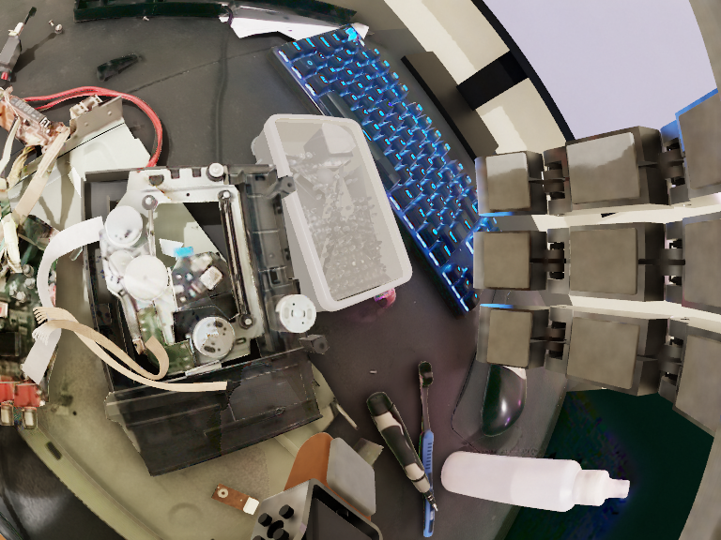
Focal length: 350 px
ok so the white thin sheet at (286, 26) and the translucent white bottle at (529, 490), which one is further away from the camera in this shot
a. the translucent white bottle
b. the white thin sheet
b
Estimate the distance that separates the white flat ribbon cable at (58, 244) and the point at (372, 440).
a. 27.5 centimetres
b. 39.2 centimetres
a
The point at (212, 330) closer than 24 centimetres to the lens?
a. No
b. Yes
b
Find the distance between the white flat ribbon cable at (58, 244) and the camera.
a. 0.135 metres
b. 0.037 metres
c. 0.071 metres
a
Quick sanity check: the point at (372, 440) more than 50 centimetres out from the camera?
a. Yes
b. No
b
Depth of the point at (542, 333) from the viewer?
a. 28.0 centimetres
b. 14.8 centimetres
b
